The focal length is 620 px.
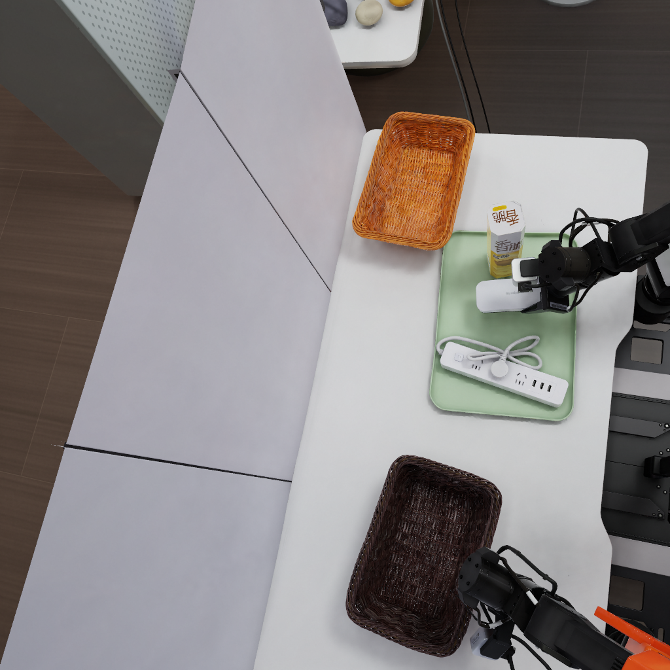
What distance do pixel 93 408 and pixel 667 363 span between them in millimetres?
1099

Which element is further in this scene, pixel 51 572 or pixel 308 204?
pixel 308 204

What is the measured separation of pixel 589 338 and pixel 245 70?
793 mm

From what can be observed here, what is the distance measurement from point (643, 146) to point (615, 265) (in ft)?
1.50

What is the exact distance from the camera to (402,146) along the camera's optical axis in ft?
4.49

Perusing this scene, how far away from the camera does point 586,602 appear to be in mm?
1077

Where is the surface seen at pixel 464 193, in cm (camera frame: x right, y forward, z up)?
(27.6, 133.1, 30.1)

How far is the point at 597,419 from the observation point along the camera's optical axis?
1.15 metres

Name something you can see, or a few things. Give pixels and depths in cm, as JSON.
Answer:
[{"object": "yellow food box", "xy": [502, 237], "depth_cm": 107.3}, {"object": "steamed bun", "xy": [365, 13], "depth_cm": 146.9}, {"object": "white power strip", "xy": [508, 373], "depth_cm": 117.6}]

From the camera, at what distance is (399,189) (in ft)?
4.45

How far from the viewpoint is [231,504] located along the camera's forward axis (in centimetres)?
97.2

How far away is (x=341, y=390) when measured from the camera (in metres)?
1.28

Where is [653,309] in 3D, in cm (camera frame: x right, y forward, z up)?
(61.8, 121.0, 5.0)

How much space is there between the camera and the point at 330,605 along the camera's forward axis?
117.2 cm

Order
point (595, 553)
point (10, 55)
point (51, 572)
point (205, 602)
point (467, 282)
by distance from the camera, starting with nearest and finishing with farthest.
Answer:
1. point (51, 572)
2. point (205, 602)
3. point (595, 553)
4. point (467, 282)
5. point (10, 55)

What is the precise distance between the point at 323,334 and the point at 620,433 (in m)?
0.62

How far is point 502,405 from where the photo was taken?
1192mm

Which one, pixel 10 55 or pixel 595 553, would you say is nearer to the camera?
pixel 595 553
